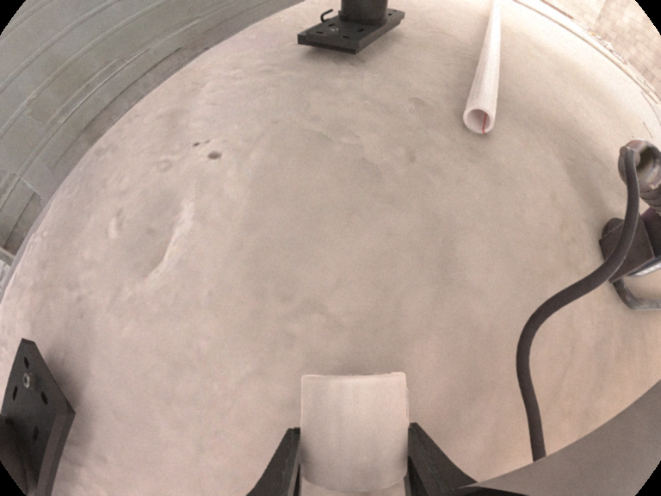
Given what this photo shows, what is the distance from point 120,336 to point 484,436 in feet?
0.802

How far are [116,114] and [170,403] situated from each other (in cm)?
63.4

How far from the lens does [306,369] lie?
13.8 centimetres

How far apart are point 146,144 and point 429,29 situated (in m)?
0.495

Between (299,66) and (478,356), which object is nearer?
(478,356)

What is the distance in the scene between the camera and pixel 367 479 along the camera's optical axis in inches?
2.57

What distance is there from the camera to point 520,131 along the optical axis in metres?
0.233

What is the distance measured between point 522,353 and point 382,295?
0.087m

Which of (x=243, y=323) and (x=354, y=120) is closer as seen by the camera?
(x=243, y=323)

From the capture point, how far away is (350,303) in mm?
154

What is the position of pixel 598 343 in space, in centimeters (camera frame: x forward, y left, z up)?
(13.4, -22.0, -7.8)

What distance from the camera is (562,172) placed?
210 mm

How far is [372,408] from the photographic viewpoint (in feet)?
0.253

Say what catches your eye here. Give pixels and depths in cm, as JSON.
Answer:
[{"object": "long white pipe", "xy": [479, 108], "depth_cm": 19.9}, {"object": "white pipe fitting", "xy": [360, 441], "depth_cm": 7.1}]

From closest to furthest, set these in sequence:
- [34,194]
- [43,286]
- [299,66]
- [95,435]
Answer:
[95,435] < [43,286] < [299,66] < [34,194]

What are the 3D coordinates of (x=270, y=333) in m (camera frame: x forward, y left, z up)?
(0.146, 0.034, -0.049)

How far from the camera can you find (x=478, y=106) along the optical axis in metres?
0.198

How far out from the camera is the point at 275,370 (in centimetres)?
13.7
